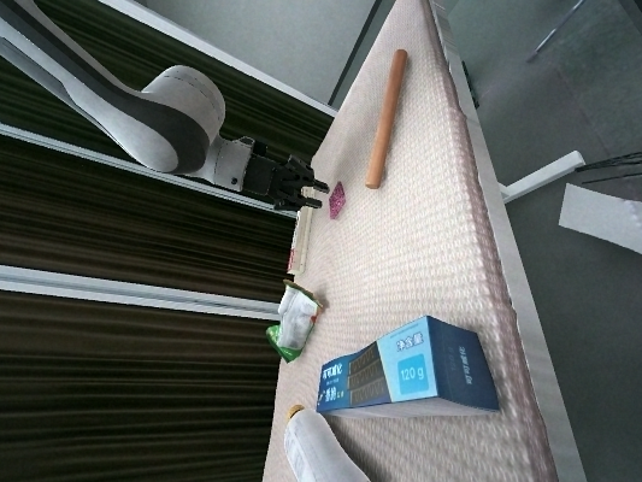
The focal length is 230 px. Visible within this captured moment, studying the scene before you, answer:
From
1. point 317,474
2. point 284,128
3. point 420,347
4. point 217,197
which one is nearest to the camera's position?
point 420,347

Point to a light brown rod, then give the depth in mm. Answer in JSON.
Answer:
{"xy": [401, 59], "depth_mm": 365}

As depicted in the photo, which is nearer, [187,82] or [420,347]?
[420,347]

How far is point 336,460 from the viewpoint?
0.772ft

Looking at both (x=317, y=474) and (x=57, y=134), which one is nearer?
(x=317, y=474)

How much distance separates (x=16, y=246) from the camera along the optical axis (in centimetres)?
66.5

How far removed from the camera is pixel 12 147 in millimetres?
859

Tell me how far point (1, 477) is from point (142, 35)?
1183 millimetres

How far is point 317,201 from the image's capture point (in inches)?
21.38

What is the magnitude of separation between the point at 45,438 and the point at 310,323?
630mm

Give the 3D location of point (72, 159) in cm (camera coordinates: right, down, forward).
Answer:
(-85.9, -28.8, 91.5)

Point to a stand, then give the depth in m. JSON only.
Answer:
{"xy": [543, 42], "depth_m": 0.800}

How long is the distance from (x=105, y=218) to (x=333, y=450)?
0.912 m

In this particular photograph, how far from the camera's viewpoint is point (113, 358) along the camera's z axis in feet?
2.060

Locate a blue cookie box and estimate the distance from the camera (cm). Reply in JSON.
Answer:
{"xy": [355, 386], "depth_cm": 21.3}

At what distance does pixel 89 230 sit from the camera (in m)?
0.751

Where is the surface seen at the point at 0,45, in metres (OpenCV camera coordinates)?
(-0.306, -0.190, 0.259)

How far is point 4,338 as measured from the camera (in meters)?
0.585

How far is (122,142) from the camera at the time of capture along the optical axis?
1.026 ft

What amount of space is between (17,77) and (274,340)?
109.4cm
